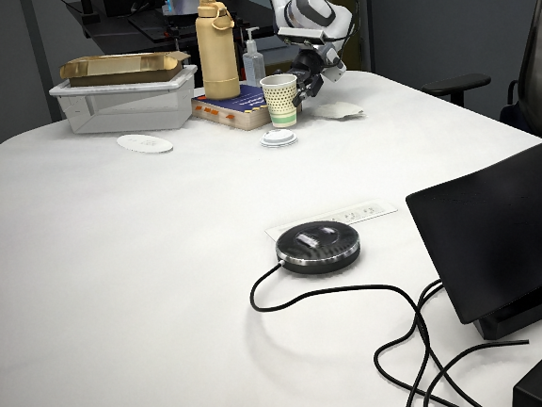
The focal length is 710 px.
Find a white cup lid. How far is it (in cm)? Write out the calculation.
Position in the image: (274, 137)
Edges: (259, 141), (297, 135)
Size in pixels = √((297 − 259)² + (141 − 135)²) = 38 px
True size ≈ 8.9 cm
Distance from the camera = focal length × true size / size in pixels = 710 × 8.9 / 38 = 166.3 cm
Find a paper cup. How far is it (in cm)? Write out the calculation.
Position in the image: (282, 91)
Edges: (278, 74), (278, 127)
Size in pixels = 127 − 74 = 53 px
True size ≈ 13.4 cm
Distance from the camera = focal length × true size / size in pixels = 710 × 13.4 / 53 = 179.5 cm
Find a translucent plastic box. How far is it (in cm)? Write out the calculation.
Position in the image: (170, 106)
Edges: (67, 118), (190, 101)
Size in pixels = √((190 − 67)² + (118 − 101)²) = 124 px
True size ≈ 31.0 cm
Distance from the camera = focal length × true size / size in pixels = 710 × 31.0 / 124 = 177.5 cm
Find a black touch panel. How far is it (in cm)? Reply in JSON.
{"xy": [468, 230], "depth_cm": 92.9}
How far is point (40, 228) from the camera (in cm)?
134.3
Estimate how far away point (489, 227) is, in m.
0.942
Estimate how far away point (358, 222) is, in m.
1.274
